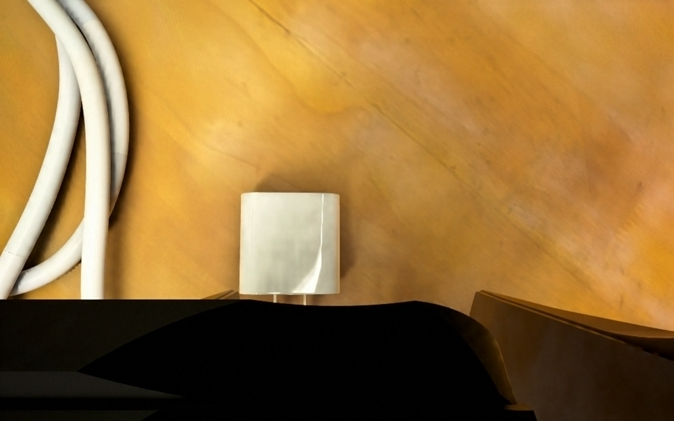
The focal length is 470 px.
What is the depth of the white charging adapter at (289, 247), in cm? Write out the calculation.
Actual size ≈ 4.1 cm
Edges: (289, 294), (290, 192)
Apparent size = √((290 - 289)² + (294 - 192)²) = 102 px
Distance from the camera = focal length · actual size / apparent size = 470 · 4.1 / 102 = 18.9 cm
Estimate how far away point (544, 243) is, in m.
0.229
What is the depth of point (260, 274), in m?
0.189
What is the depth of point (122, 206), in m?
0.215
